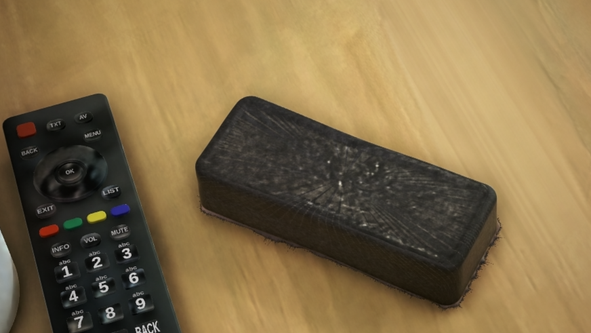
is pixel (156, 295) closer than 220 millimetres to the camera No.
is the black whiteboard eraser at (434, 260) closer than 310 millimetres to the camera No.
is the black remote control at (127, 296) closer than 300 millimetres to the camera No.
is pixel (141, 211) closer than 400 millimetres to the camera No.
